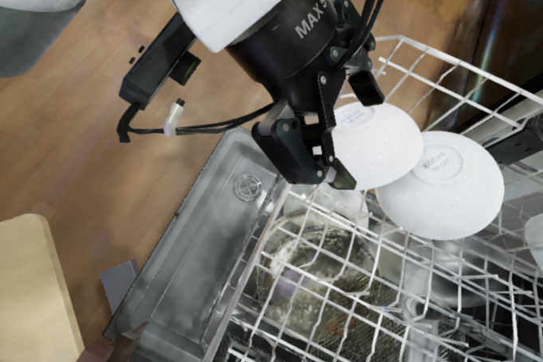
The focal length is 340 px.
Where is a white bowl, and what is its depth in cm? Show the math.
Pixel: (464, 190)
Endpoints: (410, 232), (482, 147)
Span in the image = sqrt((482 - 410)^2 + (232 - 147)^2) = 111 px
Physical span ≈ 14.9 cm
Distance = focal length * physical span / span in the image = 340 * 14.9 / 111 = 45.6 cm
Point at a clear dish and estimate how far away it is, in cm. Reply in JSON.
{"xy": [534, 240], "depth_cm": 42.0}
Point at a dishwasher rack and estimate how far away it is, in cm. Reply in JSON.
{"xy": [226, 283], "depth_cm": 64.4}
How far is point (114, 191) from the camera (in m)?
1.039
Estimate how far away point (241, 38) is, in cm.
20.0
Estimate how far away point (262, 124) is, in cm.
22.4
